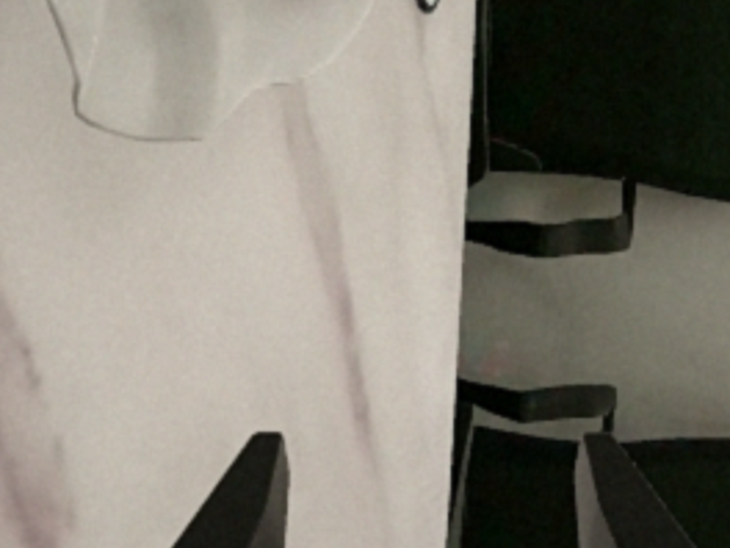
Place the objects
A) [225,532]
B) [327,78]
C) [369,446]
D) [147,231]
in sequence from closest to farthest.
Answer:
[225,532], [147,231], [327,78], [369,446]

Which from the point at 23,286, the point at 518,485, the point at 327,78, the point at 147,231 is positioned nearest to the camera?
the point at 23,286

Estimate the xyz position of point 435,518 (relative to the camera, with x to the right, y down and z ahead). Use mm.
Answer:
(54, 186, 672)

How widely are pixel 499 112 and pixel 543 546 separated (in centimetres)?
65.9

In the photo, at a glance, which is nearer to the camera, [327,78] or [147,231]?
[147,231]

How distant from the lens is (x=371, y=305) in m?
0.551

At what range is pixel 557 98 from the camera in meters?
1.316

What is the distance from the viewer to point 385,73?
1.794 feet

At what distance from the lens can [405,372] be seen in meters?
0.602

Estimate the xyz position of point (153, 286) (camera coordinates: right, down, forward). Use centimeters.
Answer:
(-8.5, 0.6, 37.2)

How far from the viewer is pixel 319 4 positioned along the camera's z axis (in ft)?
0.710

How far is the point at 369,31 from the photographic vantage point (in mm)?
525

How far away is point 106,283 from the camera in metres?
0.348

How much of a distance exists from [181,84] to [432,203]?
449 millimetres

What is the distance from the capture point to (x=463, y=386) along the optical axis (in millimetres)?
1174

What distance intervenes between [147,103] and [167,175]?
0.201 m

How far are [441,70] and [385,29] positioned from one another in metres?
0.087

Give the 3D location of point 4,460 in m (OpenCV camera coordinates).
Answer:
(-0.121, 0.063, 0.309)

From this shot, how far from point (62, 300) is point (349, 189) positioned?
0.219m

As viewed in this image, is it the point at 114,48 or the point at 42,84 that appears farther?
the point at 42,84

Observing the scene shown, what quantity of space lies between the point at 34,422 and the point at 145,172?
0.105m

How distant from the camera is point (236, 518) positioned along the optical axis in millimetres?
111

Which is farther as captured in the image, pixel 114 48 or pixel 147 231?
pixel 147 231
